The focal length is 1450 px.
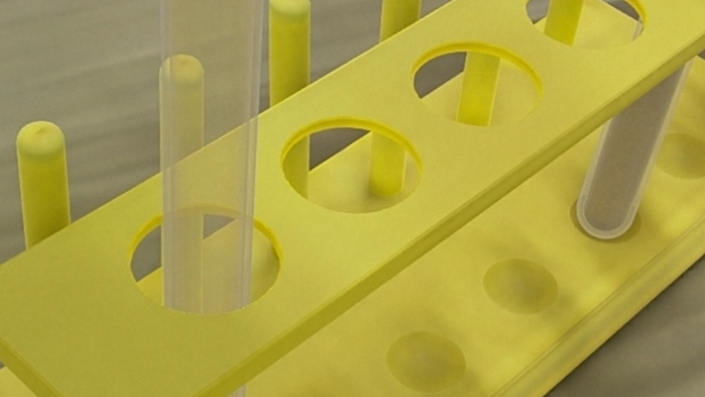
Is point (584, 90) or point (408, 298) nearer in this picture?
point (584, 90)

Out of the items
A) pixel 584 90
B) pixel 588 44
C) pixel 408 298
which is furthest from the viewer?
pixel 588 44

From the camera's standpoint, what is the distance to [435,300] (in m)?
0.32

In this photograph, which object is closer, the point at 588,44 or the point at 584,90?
the point at 584,90

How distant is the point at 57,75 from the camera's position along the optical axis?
38.0 centimetres

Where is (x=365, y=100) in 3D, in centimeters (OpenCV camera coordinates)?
(0.2, -1.7, 24.9)

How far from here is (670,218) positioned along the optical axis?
343 millimetres

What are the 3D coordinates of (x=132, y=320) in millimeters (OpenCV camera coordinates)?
(-32, 18, 209)

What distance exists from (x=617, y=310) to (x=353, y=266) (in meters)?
0.12

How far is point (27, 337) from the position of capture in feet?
0.67

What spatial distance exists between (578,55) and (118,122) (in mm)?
146

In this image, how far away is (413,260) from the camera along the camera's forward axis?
8.98 inches

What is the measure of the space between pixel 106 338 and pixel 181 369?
1.2 cm

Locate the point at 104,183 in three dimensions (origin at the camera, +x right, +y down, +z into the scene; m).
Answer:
(-0.060, -0.004, 0.352)

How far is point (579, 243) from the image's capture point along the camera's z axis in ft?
1.10

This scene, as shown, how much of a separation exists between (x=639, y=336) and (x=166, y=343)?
15.4cm

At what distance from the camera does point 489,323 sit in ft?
1.04

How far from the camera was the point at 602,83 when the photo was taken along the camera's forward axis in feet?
0.84

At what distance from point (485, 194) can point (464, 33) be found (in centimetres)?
4.1

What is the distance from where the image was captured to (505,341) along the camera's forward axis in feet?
1.02

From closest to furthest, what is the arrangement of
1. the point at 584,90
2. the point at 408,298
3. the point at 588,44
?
the point at 584,90, the point at 408,298, the point at 588,44

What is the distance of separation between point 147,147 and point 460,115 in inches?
3.09

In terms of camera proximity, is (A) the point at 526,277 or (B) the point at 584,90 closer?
(B) the point at 584,90
